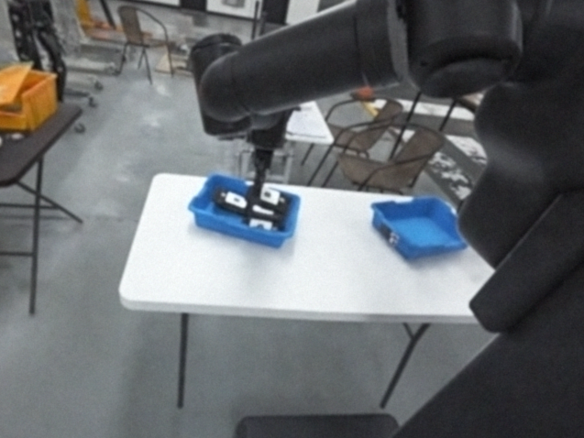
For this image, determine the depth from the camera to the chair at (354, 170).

233.2 cm.

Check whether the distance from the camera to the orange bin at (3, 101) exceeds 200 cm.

No.

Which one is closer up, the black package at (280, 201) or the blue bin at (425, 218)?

The black package.

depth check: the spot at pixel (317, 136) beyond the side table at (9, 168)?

Yes.

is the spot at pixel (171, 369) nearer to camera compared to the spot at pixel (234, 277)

No.

